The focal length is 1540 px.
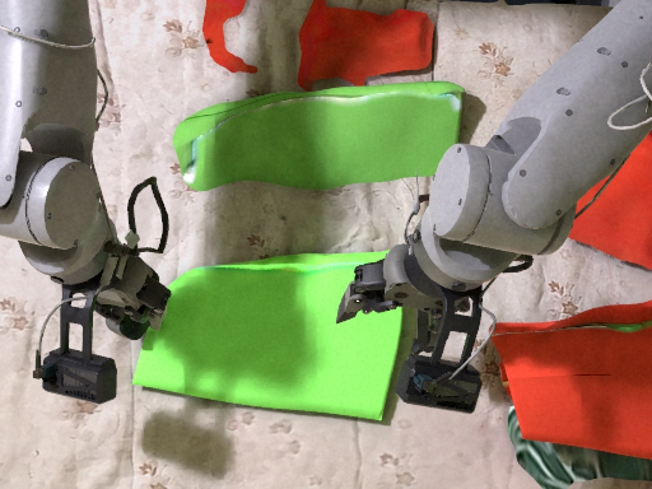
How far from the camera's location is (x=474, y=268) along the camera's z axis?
126.2 centimetres

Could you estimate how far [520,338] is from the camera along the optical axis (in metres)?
1.436

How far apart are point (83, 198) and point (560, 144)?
401mm

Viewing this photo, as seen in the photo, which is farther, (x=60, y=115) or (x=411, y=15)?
(x=411, y=15)

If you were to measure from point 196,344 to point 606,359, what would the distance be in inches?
15.65

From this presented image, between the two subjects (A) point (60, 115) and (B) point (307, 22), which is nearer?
(A) point (60, 115)

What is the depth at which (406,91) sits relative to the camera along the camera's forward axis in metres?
1.546

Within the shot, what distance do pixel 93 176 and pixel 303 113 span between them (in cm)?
30.2

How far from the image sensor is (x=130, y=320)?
1.495 metres

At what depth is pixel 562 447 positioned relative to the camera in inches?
58.38

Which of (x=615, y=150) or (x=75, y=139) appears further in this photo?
(x=75, y=139)

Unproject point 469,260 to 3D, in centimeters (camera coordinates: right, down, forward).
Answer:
(11.7, 1.3, 126.4)

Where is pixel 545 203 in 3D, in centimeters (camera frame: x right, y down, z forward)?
(16.7, -3.2, 117.7)

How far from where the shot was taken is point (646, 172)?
1.533 meters

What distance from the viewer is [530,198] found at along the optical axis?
1174mm

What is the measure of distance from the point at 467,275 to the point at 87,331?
0.349 m

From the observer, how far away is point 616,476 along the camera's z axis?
1485 millimetres
